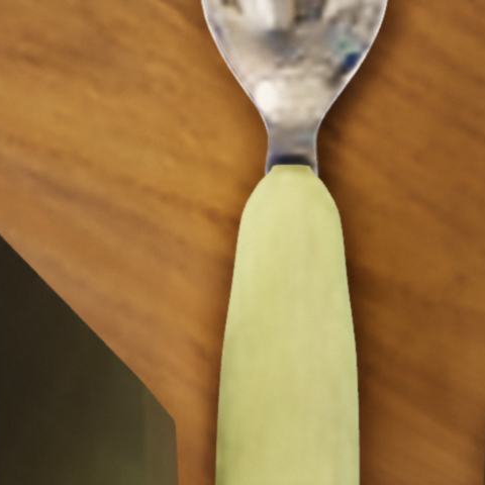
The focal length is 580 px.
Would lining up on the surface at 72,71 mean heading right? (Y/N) N
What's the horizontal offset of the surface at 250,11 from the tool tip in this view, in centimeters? Left: 1.3 cm
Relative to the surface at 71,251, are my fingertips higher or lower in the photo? Lower
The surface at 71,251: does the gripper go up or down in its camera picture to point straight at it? Up
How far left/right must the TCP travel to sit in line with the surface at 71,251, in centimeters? Left: 4.3 cm
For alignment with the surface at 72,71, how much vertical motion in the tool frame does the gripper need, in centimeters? Up: 5.6 cm
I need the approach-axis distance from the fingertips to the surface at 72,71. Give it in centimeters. ~2.7 cm
